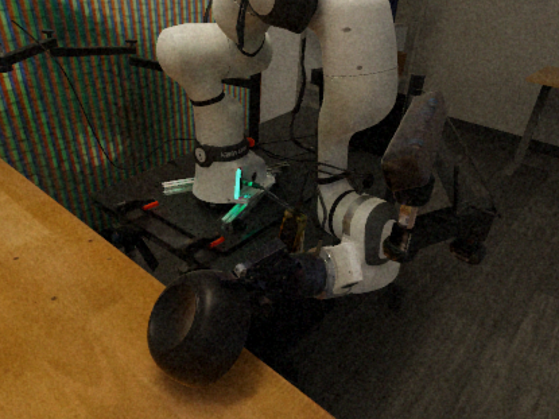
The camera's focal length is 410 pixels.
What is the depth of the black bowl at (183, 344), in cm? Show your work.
Real size ≈ 14.2 cm
Opposite edges: (172, 378), (220, 283)
Apparent size = √((220 - 172)² + (378 - 283)²) = 106 px
Distance = focal length · real size / apparent size = 410 · 14.2 / 106 = 54.9 cm
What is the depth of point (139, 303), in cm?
73.1
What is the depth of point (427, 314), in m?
1.817
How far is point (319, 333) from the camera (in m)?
1.406
